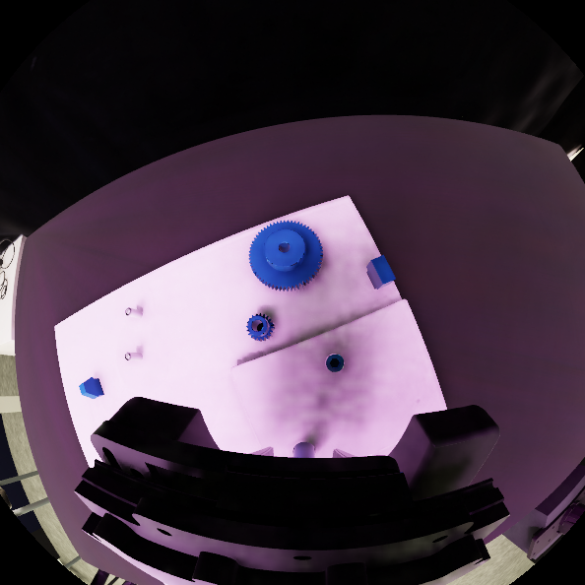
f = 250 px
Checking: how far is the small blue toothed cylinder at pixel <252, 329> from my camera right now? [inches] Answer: Depth: 7 in.
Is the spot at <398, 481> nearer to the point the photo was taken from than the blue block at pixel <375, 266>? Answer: Yes.
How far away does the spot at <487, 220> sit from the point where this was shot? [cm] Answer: It's roughly 22 cm from the lens.
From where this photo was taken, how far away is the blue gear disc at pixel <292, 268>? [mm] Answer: Around 195 mm.
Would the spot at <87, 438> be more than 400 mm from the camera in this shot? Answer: No.
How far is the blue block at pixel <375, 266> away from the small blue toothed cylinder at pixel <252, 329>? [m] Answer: Approximately 0.10 m.
